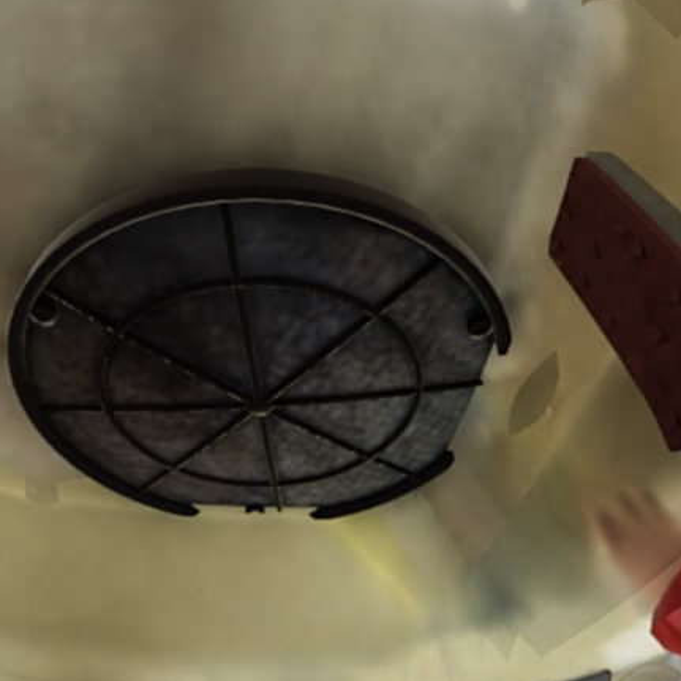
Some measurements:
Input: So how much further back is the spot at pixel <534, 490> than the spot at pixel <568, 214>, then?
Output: 10.4 cm
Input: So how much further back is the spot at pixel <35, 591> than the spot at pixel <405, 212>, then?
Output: 6.9 cm
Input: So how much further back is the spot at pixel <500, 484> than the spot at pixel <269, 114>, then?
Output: 7.0 cm
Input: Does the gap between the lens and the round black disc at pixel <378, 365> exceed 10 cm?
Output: yes
